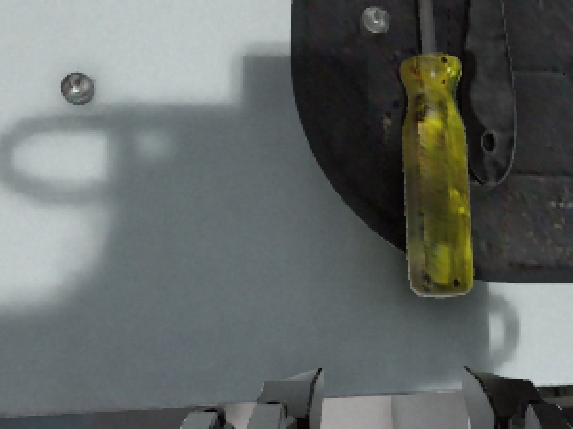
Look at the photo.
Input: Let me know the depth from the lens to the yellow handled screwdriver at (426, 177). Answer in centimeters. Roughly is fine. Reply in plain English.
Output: The distance from the camera to the yellow handled screwdriver at (426, 177) is 27 centimeters.
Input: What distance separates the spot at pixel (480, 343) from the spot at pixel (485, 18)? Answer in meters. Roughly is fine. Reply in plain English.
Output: The distance from the spot at pixel (480, 343) to the spot at pixel (485, 18) is 0.12 meters.
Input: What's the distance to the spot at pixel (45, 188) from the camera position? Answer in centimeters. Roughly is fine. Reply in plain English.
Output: The camera sees the spot at pixel (45, 188) at a depth of 28 centimeters.
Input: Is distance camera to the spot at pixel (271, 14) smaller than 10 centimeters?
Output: no
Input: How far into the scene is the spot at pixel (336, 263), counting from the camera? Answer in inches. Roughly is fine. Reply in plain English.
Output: Measured from the camera, the spot at pixel (336, 263) is 11 inches away.
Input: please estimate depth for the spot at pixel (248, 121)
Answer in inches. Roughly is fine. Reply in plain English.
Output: Along the camera's viewing axis, the spot at pixel (248, 121) is 12 inches out.
